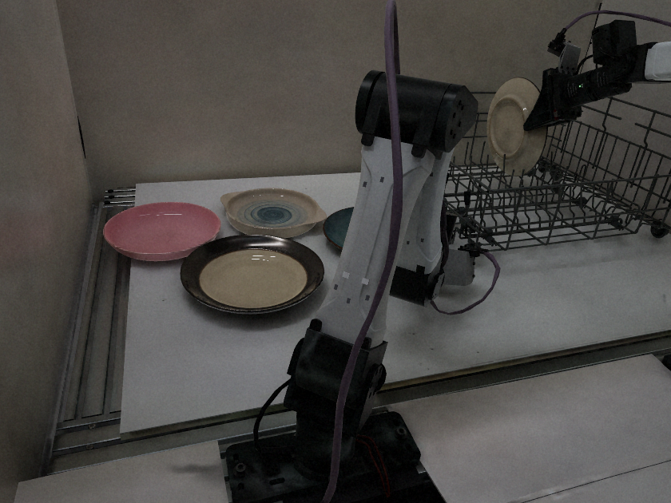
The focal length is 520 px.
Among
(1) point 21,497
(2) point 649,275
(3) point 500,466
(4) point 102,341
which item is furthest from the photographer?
(2) point 649,275

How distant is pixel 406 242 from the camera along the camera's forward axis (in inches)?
24.29

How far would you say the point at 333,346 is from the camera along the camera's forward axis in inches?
19.18

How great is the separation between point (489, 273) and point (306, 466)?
0.535m

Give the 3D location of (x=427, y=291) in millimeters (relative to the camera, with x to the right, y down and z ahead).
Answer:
(117, 50, 648)

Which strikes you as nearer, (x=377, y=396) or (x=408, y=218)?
(x=408, y=218)

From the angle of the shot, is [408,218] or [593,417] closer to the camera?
[408,218]

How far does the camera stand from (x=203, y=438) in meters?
0.594

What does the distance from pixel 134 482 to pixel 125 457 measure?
0.057 metres

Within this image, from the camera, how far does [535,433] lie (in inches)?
23.62

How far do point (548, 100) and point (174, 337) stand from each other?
824 millimetres

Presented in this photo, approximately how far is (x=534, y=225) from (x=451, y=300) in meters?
0.383

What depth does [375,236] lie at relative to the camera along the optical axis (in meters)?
0.479

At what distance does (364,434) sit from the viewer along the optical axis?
57.8 centimetres

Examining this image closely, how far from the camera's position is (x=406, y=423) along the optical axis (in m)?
0.603

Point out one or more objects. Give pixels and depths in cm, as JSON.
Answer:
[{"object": "beige shallow dish", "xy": [269, 213], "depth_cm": 104.9}, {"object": "grey wire dish rack", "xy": [487, 232], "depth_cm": 95.1}, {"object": "dark-rimmed cream plate", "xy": [280, 261], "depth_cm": 89.7}, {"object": "pink dish", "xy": [127, 232], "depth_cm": 95.5}]

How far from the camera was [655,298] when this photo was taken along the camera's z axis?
89.0 cm

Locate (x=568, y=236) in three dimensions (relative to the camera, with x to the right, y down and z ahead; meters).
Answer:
(0.490, -0.031, 1.073)
